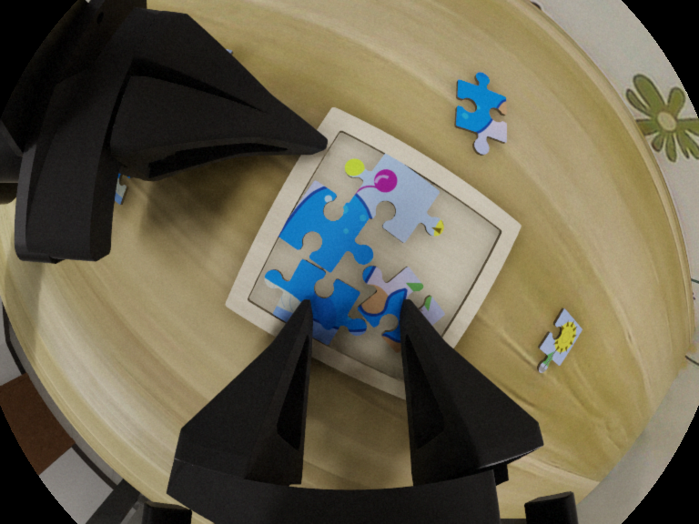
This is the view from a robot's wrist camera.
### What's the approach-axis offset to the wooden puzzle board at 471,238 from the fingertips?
Around 2 centimetres to go.

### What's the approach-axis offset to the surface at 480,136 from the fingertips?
Around 5 centimetres to go.

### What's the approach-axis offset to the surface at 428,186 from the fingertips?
Around 3 centimetres to go.

